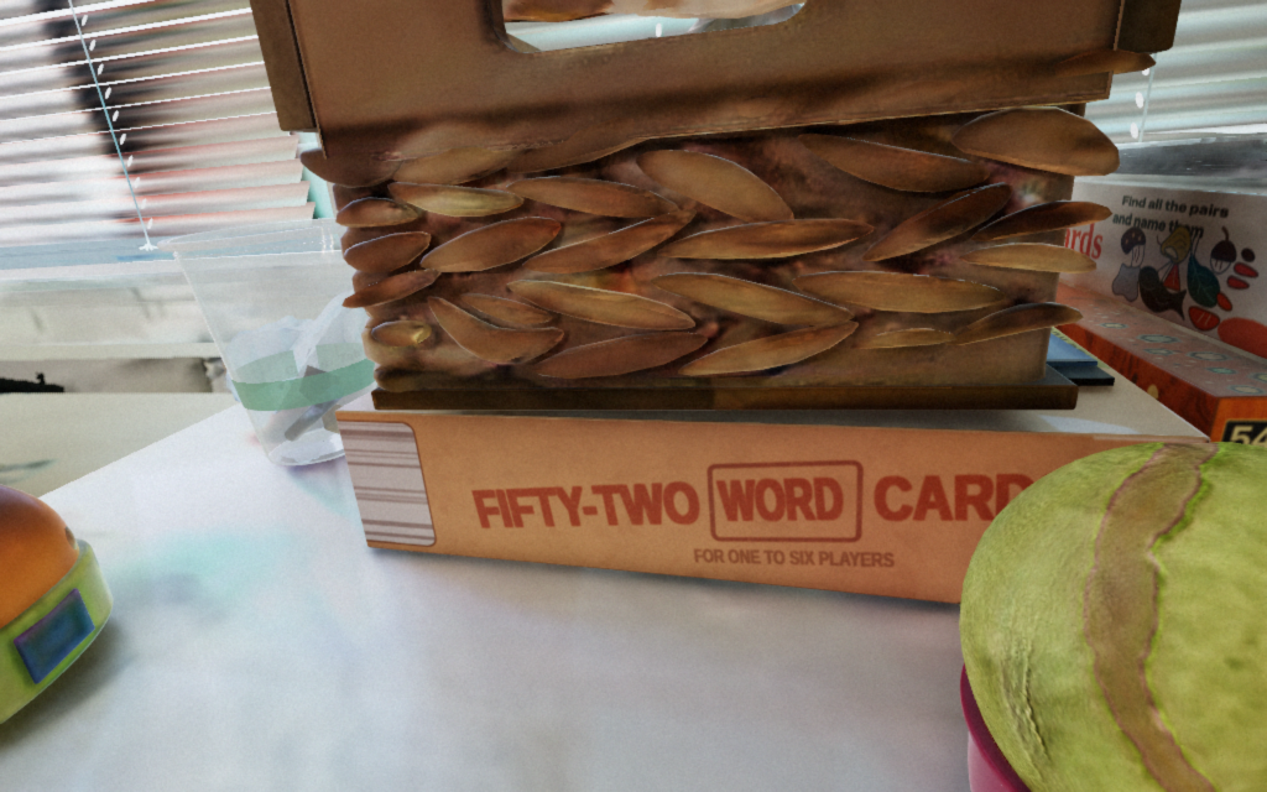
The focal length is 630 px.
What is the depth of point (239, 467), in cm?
31.6
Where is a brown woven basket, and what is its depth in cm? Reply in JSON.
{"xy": [822, 135], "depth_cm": 13.8}
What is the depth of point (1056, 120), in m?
0.126
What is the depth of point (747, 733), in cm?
14.8
